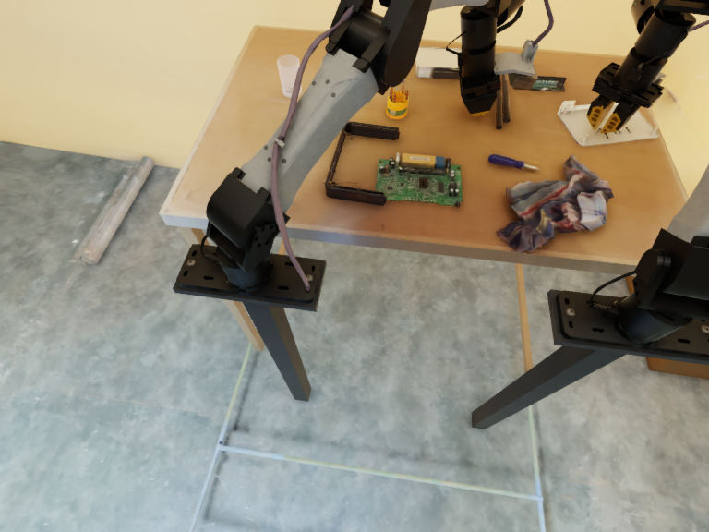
Input: How far away from the viewer does the green circuit board at (408, 184) sit?
Output: 67.5 cm.
Input: How far away from the viewer does the orange bit holder at (394, 113) sit?
Output: 76.1 cm.
Input: How far away from the viewer does the patterned cloth at (555, 212) sit?
Output: 62.3 cm.
Input: How far away from the viewer does the surface at (303, 166) sit?
Output: 46.7 cm.
Input: How far away from the viewer does the pipe at (94, 244) sit?
Output: 139.3 cm.
